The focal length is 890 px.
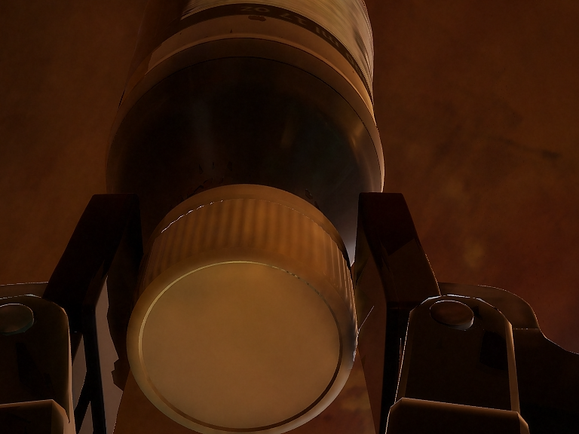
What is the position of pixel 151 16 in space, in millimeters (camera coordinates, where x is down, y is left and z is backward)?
(-49, 34, -217)

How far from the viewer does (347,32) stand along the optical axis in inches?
8.05

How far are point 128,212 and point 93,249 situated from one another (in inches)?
0.47

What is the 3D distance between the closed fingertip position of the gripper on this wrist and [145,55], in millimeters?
59

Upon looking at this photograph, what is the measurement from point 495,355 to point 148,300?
4.7cm

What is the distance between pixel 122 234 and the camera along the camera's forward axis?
4.86 inches

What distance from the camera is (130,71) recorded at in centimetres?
19.3

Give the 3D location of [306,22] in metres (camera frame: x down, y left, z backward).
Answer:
(-0.040, -0.003, -0.183)

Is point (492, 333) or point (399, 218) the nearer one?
point (492, 333)

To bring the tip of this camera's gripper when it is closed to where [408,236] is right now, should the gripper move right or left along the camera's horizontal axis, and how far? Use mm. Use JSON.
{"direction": "right", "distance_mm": 23}

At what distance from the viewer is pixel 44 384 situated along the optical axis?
85 millimetres

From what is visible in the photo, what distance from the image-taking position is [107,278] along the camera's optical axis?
0.113m

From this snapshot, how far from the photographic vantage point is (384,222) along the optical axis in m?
0.128

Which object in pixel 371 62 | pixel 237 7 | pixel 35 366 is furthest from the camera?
pixel 371 62

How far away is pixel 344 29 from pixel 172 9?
4.0 centimetres

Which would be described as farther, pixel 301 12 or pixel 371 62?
pixel 371 62

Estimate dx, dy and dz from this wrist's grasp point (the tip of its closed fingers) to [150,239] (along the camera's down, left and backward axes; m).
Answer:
(-0.002, 0.014, 0.011)

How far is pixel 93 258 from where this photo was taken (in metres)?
0.117

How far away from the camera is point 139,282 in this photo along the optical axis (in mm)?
122

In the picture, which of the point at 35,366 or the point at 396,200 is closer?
the point at 35,366

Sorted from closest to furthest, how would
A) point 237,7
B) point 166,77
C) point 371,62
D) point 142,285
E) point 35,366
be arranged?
point 35,366
point 142,285
point 166,77
point 237,7
point 371,62

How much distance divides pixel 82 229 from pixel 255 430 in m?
0.038

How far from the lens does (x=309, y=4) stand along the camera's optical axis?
0.198 m

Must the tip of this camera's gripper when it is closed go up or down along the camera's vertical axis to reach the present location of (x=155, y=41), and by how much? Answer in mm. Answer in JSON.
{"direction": "up", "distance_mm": 42}

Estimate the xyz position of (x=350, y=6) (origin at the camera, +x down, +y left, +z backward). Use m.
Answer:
(-0.054, -0.016, -0.228)

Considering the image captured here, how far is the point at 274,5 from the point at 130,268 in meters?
0.078
